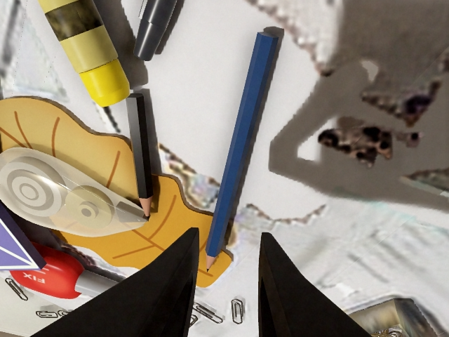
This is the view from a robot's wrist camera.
The forward offset of the blue pencil seen at (222, 204) from the gripper's fingertips along the tool axis is 4 centimeters.
The planar move that aligns the end effector with pixel (406, 142) is 7 centimeters right and 2 centimeters up.
In the tool frame, the up-or-down offset from the tool line to the yellow glue stick seen at (81, 34) is 6 centimeters up.
The gap between the jaw tips and the translucent correction tape seen at (62, 200) is about 10 centimeters.
The distance from the fingertips to the short black pencil seen at (132, 106) is 7 centimeters.
From the fingertips, the distance to pixel (15, 259) comes to 14 centimeters.
Pixel (441, 200) lies roughly 10 centimeters from the fingertips.
The off-center distance of the yellow glue stick seen at (81, 34) from the gripper centerline is 5 centimeters left.
